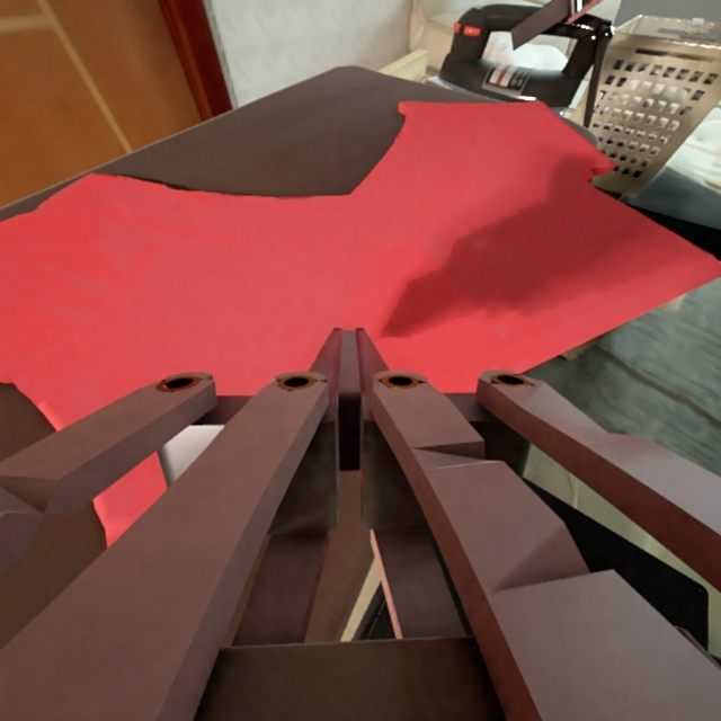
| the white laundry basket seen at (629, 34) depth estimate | 24.0 inches |
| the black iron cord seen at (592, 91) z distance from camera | 13.1 inches |
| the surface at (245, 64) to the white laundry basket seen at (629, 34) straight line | 36.5 inches |
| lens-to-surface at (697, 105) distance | 24.3 inches |
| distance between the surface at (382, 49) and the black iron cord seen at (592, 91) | 43.8 inches |
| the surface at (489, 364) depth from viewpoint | 5.5 inches |
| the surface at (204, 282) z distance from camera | 6.4 inches |
